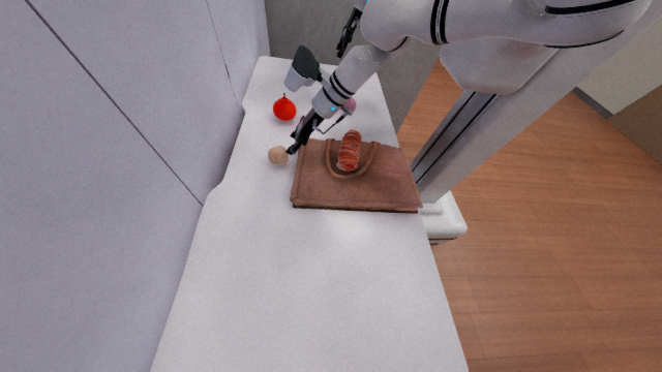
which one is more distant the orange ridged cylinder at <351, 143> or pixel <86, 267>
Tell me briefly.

That would be the orange ridged cylinder at <351, 143>.

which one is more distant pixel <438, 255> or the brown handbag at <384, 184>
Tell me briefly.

That would be pixel <438, 255>.

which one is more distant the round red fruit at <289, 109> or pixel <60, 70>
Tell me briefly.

That would be the round red fruit at <289, 109>.

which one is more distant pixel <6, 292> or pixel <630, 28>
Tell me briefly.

That would be pixel <630, 28>.

